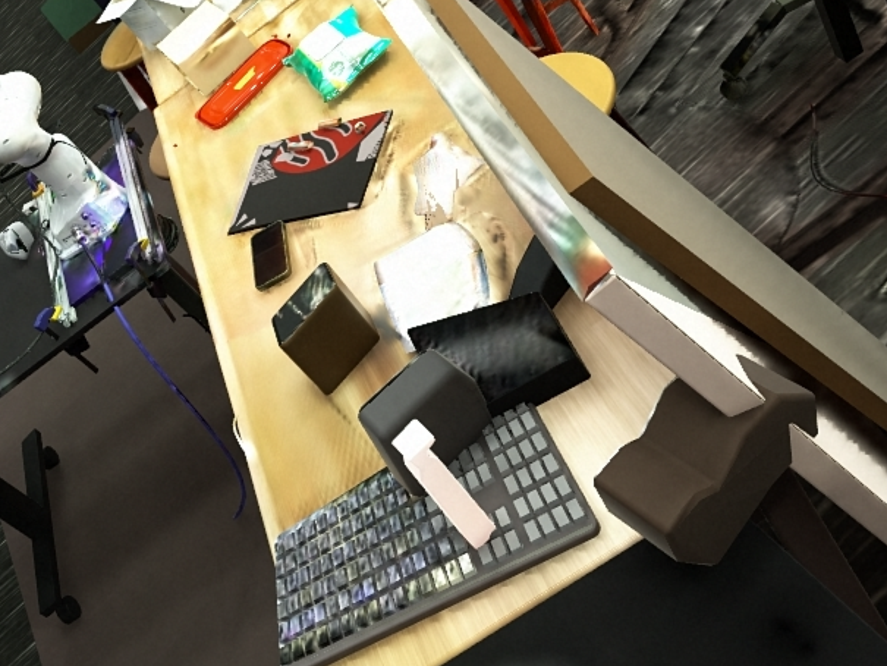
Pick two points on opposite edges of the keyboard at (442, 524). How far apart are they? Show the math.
Real size ≈ 40.2 cm
Edges: (277, 604), (567, 465)
Apparent size = √((567 − 277)² + (604 − 465)²) = 322 px
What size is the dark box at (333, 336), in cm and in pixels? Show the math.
Real size ≈ 14.3 cm
Edges: (292, 295), (359, 362)
Apparent size = √((359 − 292)² + (362 − 295)²) = 95 px
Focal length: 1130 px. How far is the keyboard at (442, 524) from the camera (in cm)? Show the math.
Depth = focal length × real size / apparent size = 1130 × 40.2 / 322 = 141.1 cm
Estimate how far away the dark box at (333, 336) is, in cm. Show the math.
Depth = focal length × real size / apparent size = 1130 × 14.3 / 95 = 170.1 cm
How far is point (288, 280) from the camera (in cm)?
185.1
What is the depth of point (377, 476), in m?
1.46
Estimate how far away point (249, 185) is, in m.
2.09
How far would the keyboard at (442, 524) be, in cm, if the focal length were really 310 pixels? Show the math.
Depth = focal length × real size / apparent size = 310 × 40.2 / 322 = 38.7 cm
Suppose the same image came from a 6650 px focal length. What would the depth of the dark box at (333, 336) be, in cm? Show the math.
Depth = focal length × real size / apparent size = 6650 × 14.3 / 95 = 1001.0 cm
